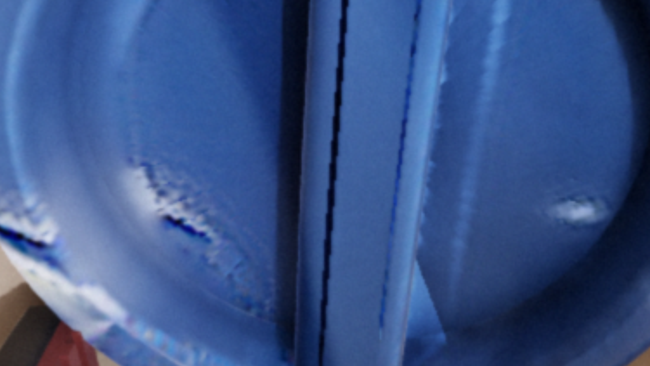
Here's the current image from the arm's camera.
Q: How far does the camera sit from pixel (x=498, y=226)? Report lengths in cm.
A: 10.3 cm
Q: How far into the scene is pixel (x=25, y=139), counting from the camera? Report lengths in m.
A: 0.092 m
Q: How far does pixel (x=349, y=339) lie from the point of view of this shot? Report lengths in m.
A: 0.103 m
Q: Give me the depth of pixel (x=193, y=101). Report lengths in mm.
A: 97 mm
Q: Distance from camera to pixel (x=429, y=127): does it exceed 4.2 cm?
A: yes
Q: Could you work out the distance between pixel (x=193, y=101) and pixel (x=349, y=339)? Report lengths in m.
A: 0.033 m
